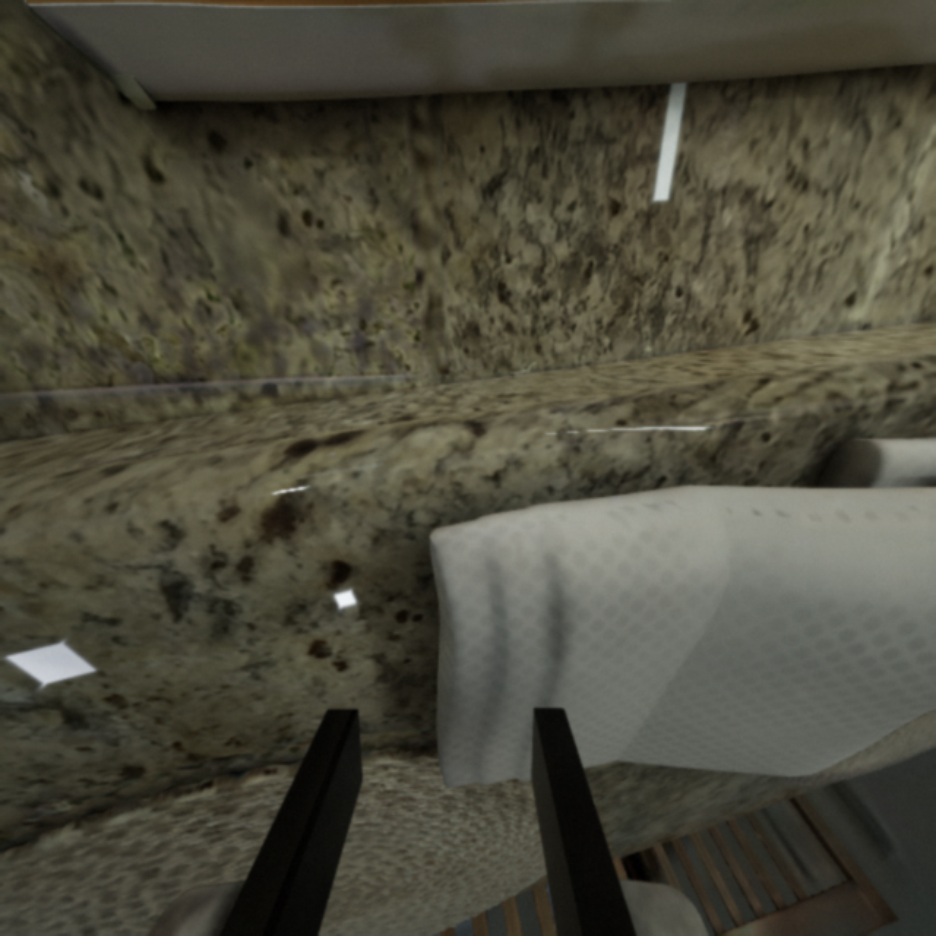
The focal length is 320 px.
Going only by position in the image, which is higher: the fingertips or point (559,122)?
point (559,122)
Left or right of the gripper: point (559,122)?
right
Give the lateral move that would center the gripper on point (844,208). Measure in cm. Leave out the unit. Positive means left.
-23.1
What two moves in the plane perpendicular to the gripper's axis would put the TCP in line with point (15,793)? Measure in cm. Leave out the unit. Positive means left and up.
+15.5, -5.2
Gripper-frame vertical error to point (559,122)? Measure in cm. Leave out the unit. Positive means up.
+21.4
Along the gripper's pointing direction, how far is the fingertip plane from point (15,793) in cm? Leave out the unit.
2.5
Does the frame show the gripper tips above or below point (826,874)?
above
